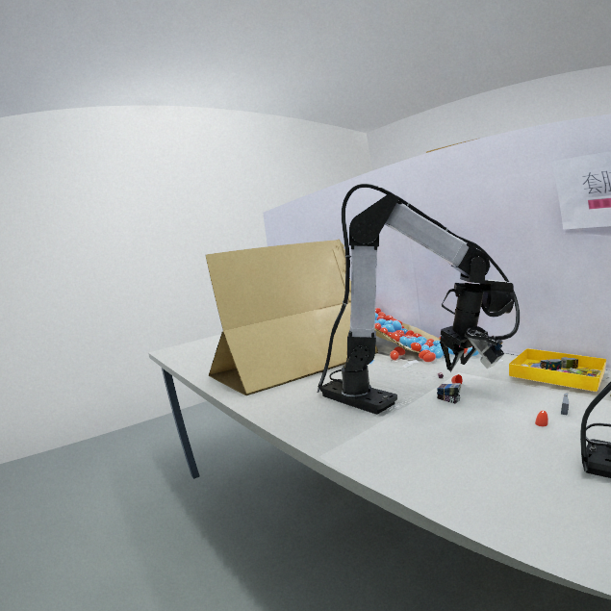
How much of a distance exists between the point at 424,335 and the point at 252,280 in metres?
0.614

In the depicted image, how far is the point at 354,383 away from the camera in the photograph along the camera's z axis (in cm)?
75.4

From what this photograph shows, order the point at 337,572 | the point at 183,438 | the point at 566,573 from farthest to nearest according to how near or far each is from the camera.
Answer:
the point at 183,438, the point at 337,572, the point at 566,573

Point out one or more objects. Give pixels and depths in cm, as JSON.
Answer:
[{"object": "yellow tray", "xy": [521, 360], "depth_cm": 80.2}]

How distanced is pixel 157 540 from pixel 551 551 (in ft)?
4.989

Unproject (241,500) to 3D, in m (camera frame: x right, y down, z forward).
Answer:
(-0.314, 0.944, 1.467)

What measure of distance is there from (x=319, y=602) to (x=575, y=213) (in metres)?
1.401

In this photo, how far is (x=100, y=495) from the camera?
1.494 metres

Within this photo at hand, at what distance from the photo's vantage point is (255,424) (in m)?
0.731

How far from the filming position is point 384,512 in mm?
1270

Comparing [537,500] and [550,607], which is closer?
[537,500]

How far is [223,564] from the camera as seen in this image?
1.048 metres

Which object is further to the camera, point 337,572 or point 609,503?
point 337,572

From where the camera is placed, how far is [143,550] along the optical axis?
1.100m

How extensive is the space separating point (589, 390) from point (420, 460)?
0.457 m

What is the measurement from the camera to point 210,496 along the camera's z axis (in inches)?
59.35

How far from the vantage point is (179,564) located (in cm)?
103.8

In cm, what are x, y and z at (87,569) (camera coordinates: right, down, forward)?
(-92.7, 109.4, 93.8)
